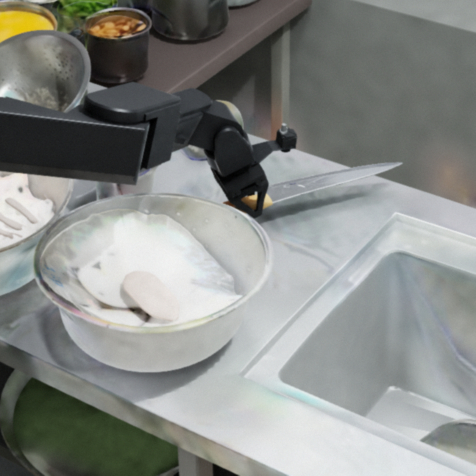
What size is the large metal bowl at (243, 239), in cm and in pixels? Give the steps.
Real size ≈ 31.5 cm
Edges: (36, 282), (266, 282)
Size in pixels = 266 − 36 = 230 px
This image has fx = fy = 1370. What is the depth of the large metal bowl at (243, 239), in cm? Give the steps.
Distance from the camera = focal length × real size / size in pixels = 1370 × 31.5 / 230 = 187.6 cm
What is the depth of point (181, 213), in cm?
206.7
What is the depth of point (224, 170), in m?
2.077
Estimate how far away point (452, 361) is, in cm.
221.2
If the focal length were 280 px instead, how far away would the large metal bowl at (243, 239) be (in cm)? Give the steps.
Distance from the camera = focal length × real size / size in pixels = 280 × 31.5 / 230 = 38.3 cm
